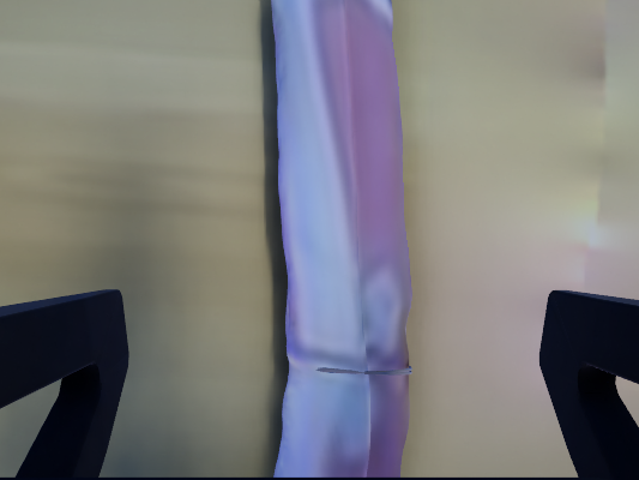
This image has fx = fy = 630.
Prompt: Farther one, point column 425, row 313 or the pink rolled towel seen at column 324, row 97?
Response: I think point column 425, row 313.

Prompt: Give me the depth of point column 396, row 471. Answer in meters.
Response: It's roughly 0.182 m from the lens.

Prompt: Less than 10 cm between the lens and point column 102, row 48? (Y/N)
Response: N.

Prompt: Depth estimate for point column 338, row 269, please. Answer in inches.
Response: Somewhere near 6.9 in.

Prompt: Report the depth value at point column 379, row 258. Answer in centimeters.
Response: Looks like 18.2 cm.

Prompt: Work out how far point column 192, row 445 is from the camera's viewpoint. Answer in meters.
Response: Roughly 0.206 m from the viewpoint.

